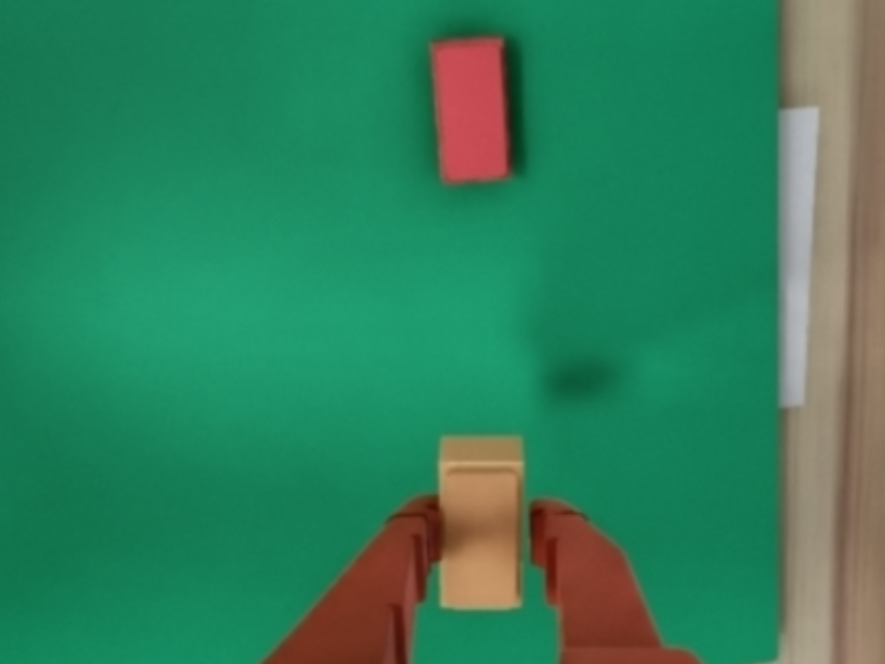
Which one is less deep in the scene, the red toy brick near (476, 89) or the beige toy brick near (484, 539)? Use a full sentence.
Looking at the red toy brick near (476, 89) and the beige toy brick near (484, 539), the camera sits closer to the beige toy brick.

I need the width of the red toy brick near (476, 89). Use a full sentence.
A gripper closing on the red toy brick near (476, 89) needs an opening of about 0.016 m.

In the real world, how wide is the beige toy brick near (484, 539)? Use a full sentence.
A gripper closing on the beige toy brick near (484, 539) needs an opening of about 0.016 m.

How long is the red toy brick near (476, 89) in reality? Use a full sentence.
The longest measurement of the red toy brick near (476, 89) is around 0.032 m.

